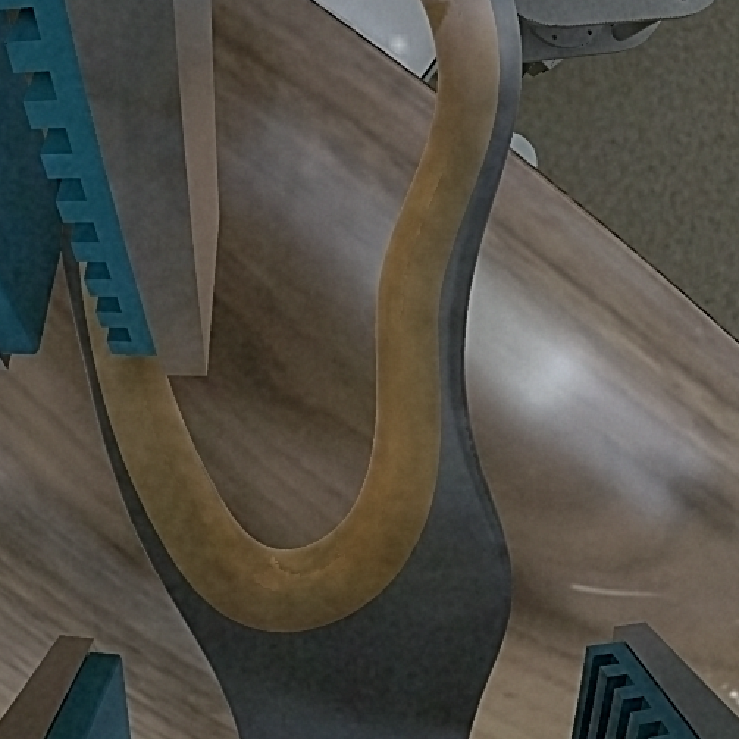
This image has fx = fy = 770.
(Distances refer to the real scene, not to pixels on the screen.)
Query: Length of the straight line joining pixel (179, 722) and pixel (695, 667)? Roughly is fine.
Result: approx. 12 centimeters
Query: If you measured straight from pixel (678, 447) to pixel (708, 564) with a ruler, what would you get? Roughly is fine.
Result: approx. 3 centimeters
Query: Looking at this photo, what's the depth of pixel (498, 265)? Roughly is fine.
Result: approx. 14 centimeters
